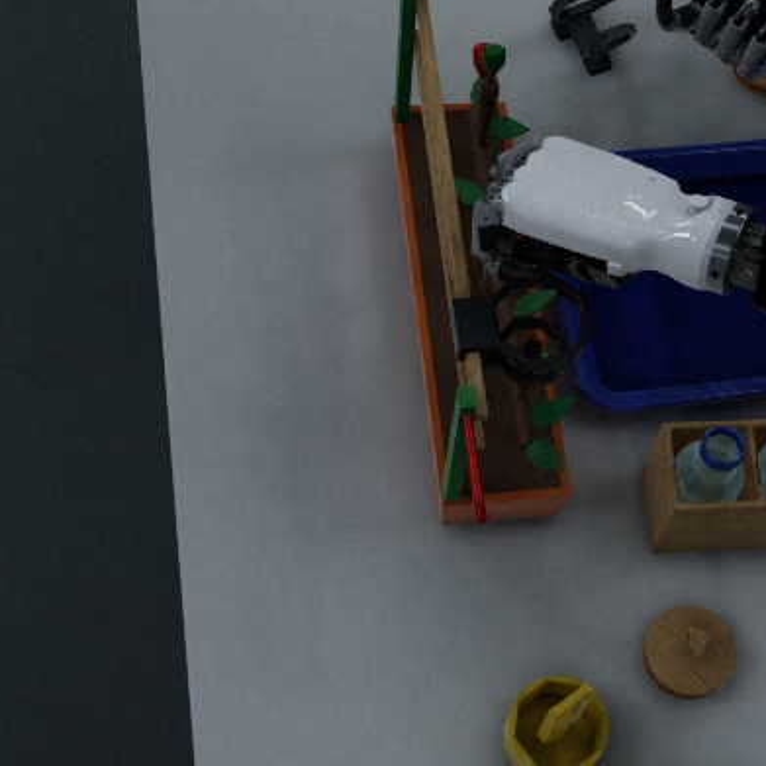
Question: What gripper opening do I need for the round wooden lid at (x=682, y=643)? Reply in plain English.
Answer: Edge to edge, the round wooden lid at (x=682, y=643) spans 2.4 inches.

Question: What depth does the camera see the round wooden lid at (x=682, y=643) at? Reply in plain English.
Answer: The estimated depth of the round wooden lid at (x=682, y=643) from the camera is 40.0 inches.

